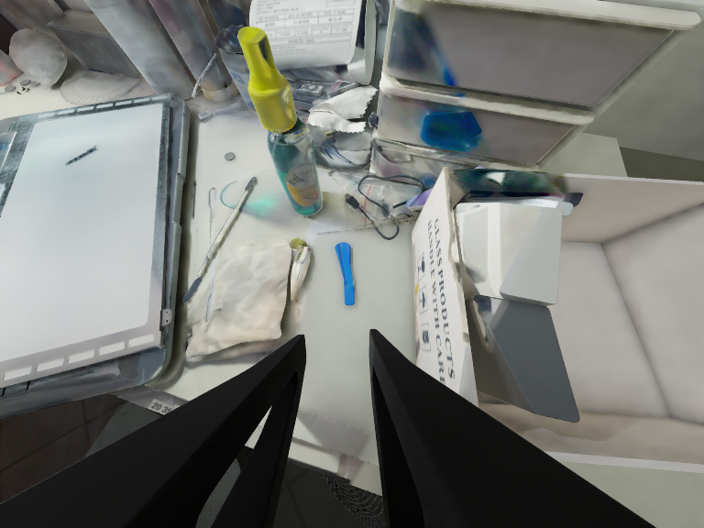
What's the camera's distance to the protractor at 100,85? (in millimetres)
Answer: Looks like 340 millimetres.
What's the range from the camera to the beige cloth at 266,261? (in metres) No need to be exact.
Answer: I'd estimate 0.22 metres.
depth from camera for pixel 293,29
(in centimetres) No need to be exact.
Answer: That's 21 centimetres.
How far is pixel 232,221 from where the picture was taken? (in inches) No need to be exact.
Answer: 10 inches or so.
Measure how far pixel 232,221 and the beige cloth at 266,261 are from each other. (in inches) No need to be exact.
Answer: Roughly 3 inches.
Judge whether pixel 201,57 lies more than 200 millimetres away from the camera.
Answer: yep
